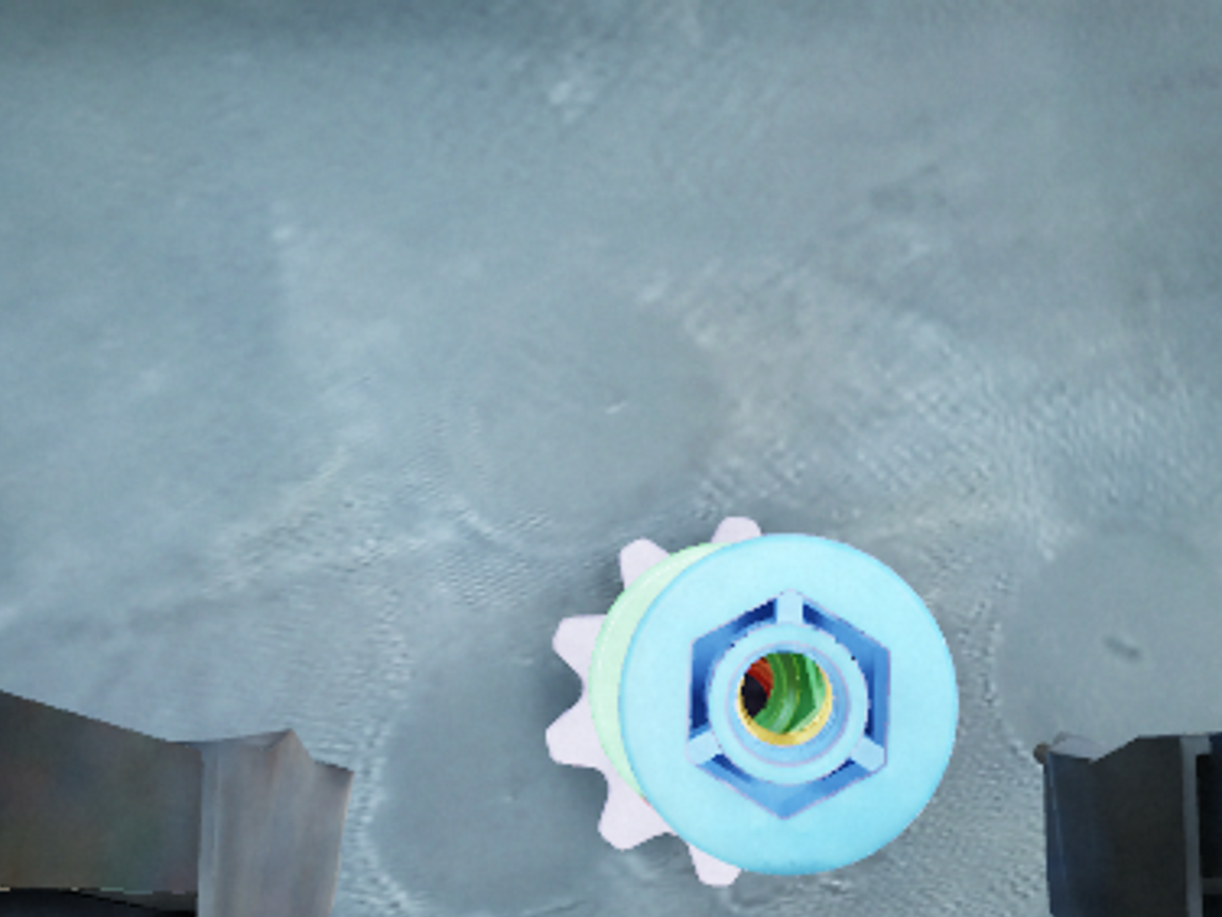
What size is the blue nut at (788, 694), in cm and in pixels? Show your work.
Physical span ≈ 3.4 cm
Opposite edges: (788, 533), (788, 874)
Apparent span = 874 - 533 = 341 px
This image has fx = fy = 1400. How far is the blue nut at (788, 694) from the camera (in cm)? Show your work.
Depth = focal length * physical span / apparent span = 1400 * 3.4 / 341 = 14.0 cm
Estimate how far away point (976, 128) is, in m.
0.22
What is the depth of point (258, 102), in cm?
22.1
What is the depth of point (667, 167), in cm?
22.0
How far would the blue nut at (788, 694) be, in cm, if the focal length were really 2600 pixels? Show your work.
Depth = focal length * physical span / apparent span = 2600 * 3.4 / 341 = 25.9 cm
